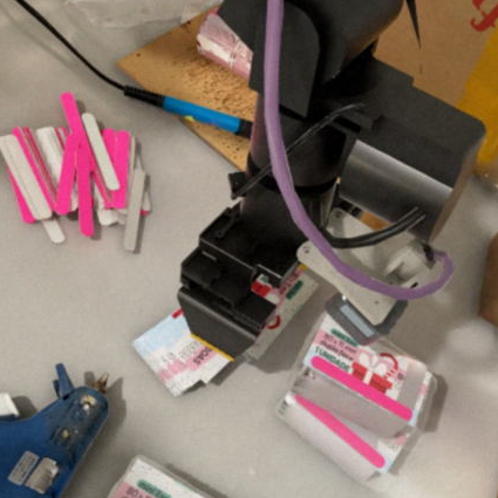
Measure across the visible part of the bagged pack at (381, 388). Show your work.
Real size: about 10.5 cm
Endpoints: (303, 346), (428, 414)
Apparent size = sqrt((428 - 303)^2 + (414 - 346)^2) = 142 px
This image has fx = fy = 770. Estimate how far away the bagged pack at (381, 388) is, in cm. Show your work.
Depth = focal length * real size / apparent size = 770 * 10.5 / 142 = 56.9 cm
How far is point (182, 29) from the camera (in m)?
0.739
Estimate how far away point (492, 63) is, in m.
0.696
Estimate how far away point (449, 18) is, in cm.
69.4
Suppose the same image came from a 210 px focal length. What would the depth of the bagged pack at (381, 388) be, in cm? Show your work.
Depth = focal length * real size / apparent size = 210 * 10.5 / 142 = 15.5 cm
